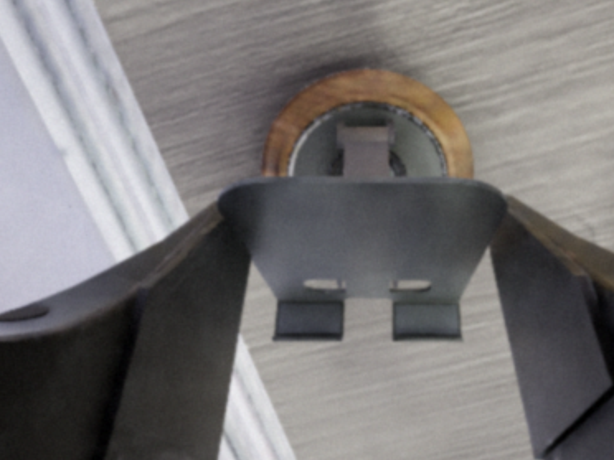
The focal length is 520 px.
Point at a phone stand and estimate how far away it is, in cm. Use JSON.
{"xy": [368, 155], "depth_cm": 20.3}
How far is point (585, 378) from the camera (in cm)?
8.9
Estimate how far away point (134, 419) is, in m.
0.081
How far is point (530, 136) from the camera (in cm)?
26.3
